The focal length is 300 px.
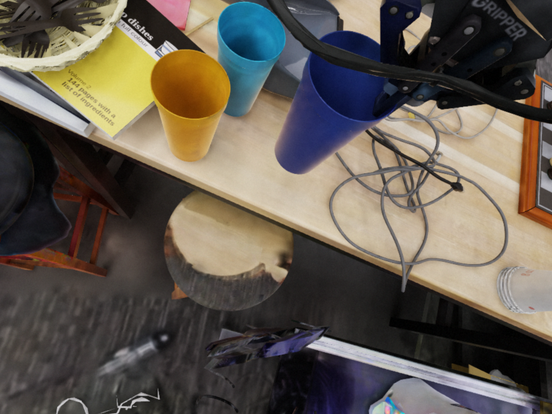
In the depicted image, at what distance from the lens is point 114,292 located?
1.229m

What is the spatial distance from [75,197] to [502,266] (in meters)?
1.285

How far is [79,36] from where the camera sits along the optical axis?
380 mm

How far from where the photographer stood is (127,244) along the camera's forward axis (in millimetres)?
1288

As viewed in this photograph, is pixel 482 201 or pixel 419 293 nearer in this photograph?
pixel 482 201

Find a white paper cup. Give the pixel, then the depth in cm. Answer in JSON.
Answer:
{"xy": [544, 296], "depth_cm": 51.4}

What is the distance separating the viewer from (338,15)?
628 millimetres

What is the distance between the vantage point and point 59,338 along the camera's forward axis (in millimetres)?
1136

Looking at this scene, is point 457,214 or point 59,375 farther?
point 59,375

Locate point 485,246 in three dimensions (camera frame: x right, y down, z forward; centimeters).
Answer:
(41.0, 7.8, 59.8)

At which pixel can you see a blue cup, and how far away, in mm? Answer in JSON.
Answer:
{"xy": [243, 51], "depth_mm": 457}

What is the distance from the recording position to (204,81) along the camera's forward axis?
38.5cm

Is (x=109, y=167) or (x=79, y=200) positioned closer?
(x=79, y=200)

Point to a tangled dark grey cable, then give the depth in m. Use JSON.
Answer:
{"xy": [390, 169], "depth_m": 0.489}

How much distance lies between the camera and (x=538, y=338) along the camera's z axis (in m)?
0.706

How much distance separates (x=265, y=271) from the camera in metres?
0.654

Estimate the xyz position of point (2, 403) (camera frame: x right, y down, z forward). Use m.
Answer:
(-0.984, 0.709, 1.040)

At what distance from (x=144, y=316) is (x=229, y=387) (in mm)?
474

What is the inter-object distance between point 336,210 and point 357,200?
0.153ft

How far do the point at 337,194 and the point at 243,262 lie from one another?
0.837 feet
